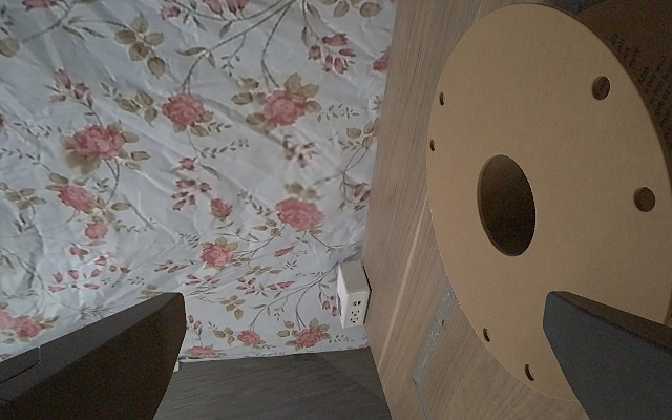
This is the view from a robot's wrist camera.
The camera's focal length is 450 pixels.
**Question:** Could you check which is nearer to the camera, the point at (636, 218) or the white power socket box located at (355, 315)?
**Answer:** The point at (636, 218)

**Question:** What's the distance from my viewpoint to the point at (406, 233)?
**Answer:** Around 60.1 cm

**Question:** I'd like the distance from the camera to the point at (442, 82).
**Answer:** Around 29.1 cm

**Question:** depth of the point at (552, 85)
**Answer:** Around 19.2 cm

**Question:** In the actual world, the white power socket box located at (355, 315) is how far from the point at (534, 306)?
**Answer:** Around 68.5 cm

**Question:** what is the distance from camera to the point at (466, 2) minus the distance to the point at (581, 376)
**Answer:** Around 27.8 cm

**Question:** Looking at this photo, what's the depth of the point at (534, 306)?
**Answer:** Around 22.9 cm

